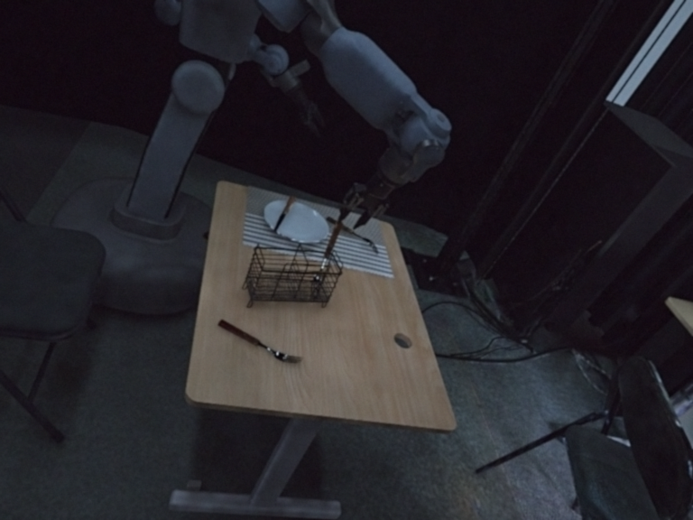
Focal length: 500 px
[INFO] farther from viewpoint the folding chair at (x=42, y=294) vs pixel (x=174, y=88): Pixel (x=174, y=88)
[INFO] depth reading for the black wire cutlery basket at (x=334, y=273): 4 feet
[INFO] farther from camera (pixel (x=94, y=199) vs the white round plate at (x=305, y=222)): Pixel (x=94, y=199)
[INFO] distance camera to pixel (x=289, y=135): 8 feet
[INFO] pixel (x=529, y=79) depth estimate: 7 feet
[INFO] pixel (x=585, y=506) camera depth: 4 feet
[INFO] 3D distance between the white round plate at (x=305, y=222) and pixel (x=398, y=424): 2 feet
